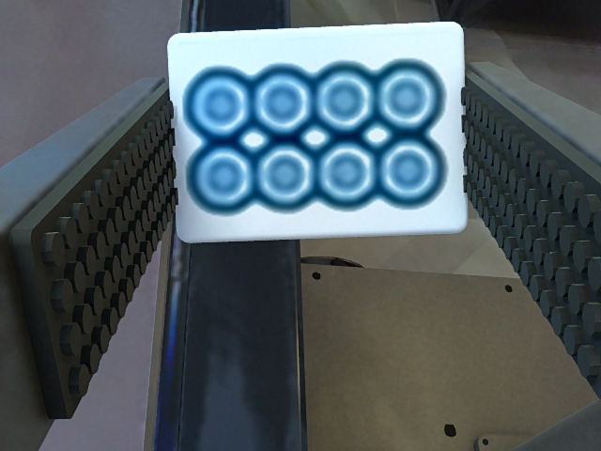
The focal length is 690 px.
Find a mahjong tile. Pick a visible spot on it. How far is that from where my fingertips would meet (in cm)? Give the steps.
Where the fingertips would meet: pixel (317, 126), depth ≈ 13.1 cm
Mahjong tile: pixel (283, 151), depth ≈ 11.9 cm
Forward = object depth - fingertip depth = 11.9 - 13.1 = -1.2 cm
Right of the fingertips ≈ -0.6 cm
Down from the fingertips ≈ 0.6 cm
Total distance = √(forward² + right² + down²) = √((-1.2)² + (-0.6)² + 0.6²) = 1.5 cm
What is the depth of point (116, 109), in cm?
10.2
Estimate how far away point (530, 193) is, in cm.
8.2
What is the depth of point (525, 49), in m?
1.456
